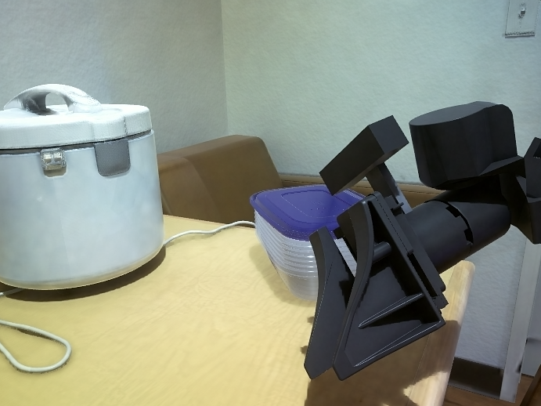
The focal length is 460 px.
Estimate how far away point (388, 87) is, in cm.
139.5
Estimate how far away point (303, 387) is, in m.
0.436
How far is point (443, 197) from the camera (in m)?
0.381
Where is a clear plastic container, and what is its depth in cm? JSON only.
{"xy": [281, 239], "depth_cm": 55.7}
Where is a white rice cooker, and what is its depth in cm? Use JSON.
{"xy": [35, 236], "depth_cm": 58.0}
